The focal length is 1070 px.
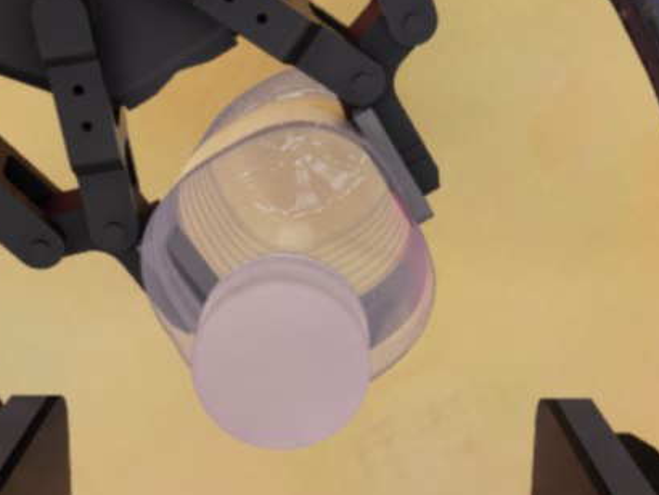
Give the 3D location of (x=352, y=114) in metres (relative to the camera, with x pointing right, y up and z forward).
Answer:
(0.006, 0.033, 0.266)

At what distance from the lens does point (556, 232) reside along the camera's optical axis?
0.42m

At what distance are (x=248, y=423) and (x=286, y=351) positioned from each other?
0.049ft

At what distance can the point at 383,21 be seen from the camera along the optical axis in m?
0.26

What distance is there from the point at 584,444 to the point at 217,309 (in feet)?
0.24

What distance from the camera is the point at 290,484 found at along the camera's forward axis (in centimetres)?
45.1

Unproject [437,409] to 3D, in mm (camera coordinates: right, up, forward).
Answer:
(45, -67, 443)

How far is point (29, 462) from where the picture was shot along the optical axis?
131 mm

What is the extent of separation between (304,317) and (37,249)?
10.7 cm

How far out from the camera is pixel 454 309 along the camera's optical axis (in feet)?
1.42

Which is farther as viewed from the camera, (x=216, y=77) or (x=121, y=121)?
(x=216, y=77)

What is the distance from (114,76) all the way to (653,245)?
254 mm

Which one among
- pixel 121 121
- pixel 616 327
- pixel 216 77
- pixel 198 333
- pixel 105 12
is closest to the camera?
pixel 198 333

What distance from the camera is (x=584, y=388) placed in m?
0.44

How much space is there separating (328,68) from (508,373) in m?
0.22

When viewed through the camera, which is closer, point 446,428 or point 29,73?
point 29,73

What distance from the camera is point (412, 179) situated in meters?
0.27

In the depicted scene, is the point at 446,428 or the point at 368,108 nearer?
the point at 368,108

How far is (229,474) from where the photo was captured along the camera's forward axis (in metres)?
0.45

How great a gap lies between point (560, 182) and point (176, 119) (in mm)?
152

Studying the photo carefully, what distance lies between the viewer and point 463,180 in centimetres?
41.9

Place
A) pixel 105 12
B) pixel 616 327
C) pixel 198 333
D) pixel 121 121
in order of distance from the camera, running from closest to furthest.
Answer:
pixel 198 333, pixel 105 12, pixel 121 121, pixel 616 327

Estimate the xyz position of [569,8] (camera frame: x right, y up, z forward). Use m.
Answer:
(0.091, 0.090, 0.403)
